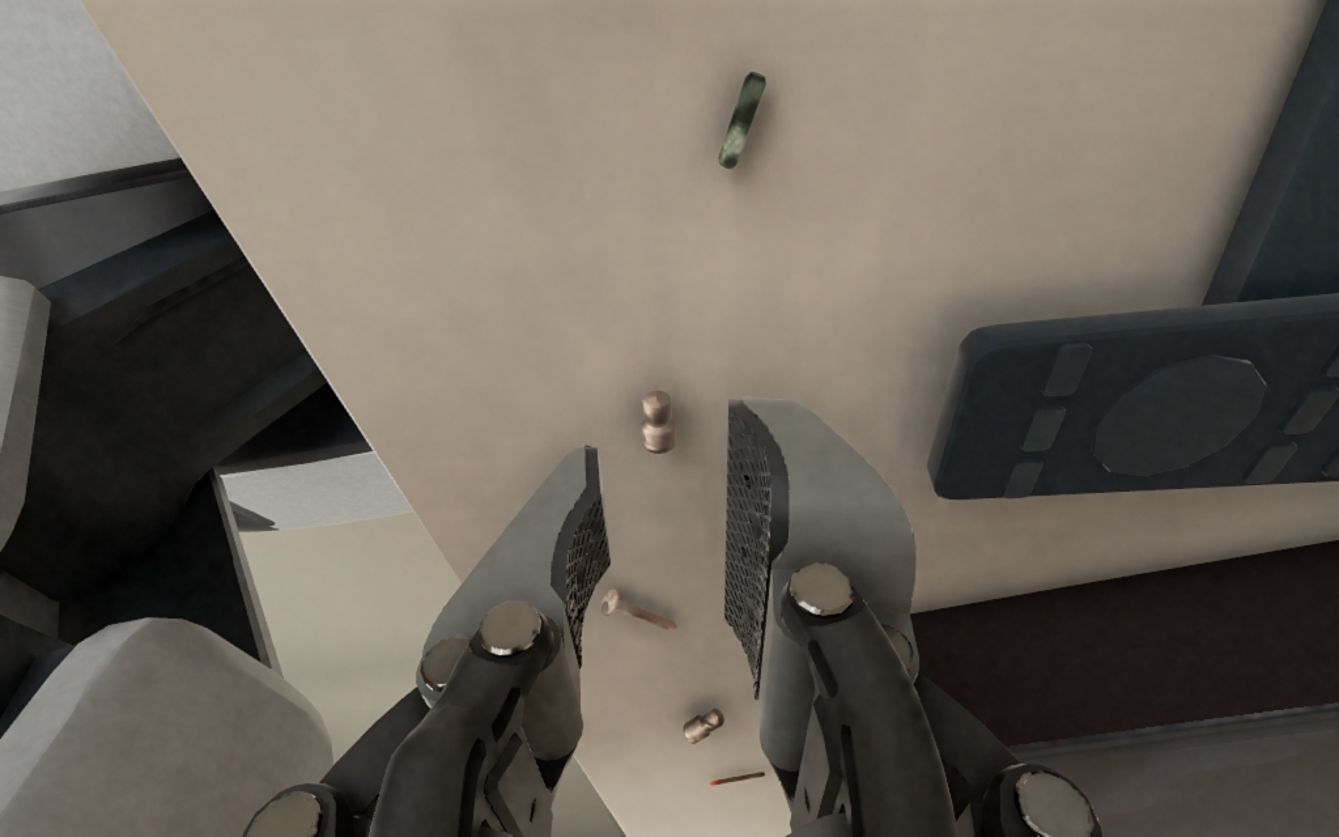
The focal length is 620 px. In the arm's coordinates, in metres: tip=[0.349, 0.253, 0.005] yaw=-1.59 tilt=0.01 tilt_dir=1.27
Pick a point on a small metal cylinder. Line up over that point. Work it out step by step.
Small metal cylinder: at (659, 440)
Where the gripper would land: (663, 432)
Offset right in the image ≈ -0.002 m
Offset up in the image ≈ -0.002 m
Image right, in the arm's axes = (cos(yaw), sin(yaw)) = (cos(-1.59), sin(-1.59)) = (-0.019, -1.000)
Image up, in the arm's axes = (-sin(yaw), cos(yaw)) = (1.000, -0.019)
Move = offset right · image right + offset up · image up = -0.002 · (-0.019, -1.000) + (-0.002) · (1.000, -0.019) = (-0.002, 0.002) m
Target = tip + move = (0.349, 0.253) + (-0.002, 0.002) = (0.347, 0.255) m
Length of the move = √((-0.002)² + 0.002²) = 0.003 m
Lined up already (within 0.02 m)? 0.003 < 0.02, so yes
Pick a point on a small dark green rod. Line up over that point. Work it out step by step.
Small dark green rod: at (730, 161)
Where the gripper would land: (663, 432)
Offset right in the image ≈ 0.014 m
Offset up in the image ≈ 0.056 m
Image right, in the arm's axes = (cos(yaw), sin(yaw)) = (cos(-1.59), sin(-1.59)) = (-0.019, -1.000)
Image up, in the arm's axes = (-sin(yaw), cos(yaw)) = (1.000, -0.019)
Move = offset right · image right + offset up · image up = 0.014 · (-0.019, -1.000) + 0.056 · (1.000, -0.019) = (0.056, -0.015) m
Target = tip + move = (0.349, 0.253) + (0.056, -0.015) = (0.405, 0.238) m
Length of the move = √(0.056² + (-0.015)²) = 0.058 m
Lined up already (within 0.02 m)? 0.058 ≥ 0.02, so no
